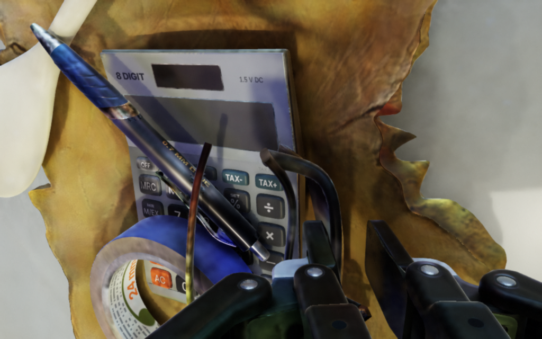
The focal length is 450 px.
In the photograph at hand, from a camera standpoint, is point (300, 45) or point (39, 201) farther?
point (39, 201)

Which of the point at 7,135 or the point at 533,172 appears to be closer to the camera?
the point at 533,172

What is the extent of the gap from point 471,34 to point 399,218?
7.9 cm

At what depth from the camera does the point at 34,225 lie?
0.34 meters

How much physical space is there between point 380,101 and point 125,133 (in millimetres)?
110

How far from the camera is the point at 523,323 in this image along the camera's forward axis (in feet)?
0.38

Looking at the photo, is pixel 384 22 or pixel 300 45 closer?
pixel 384 22

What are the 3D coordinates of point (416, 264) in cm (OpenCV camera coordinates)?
(4.1, 2.7, 12.6)

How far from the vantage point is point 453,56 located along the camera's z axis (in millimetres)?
183

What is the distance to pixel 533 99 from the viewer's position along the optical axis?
0.570ft

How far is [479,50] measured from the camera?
7.00 inches

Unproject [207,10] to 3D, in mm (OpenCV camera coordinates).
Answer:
(-29, -72, 204)

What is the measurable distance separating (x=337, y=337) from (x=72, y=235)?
0.684ft

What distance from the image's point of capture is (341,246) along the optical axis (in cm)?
16.2

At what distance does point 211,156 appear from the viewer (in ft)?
0.70

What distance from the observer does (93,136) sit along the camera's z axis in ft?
0.80

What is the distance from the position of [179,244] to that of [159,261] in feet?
0.04
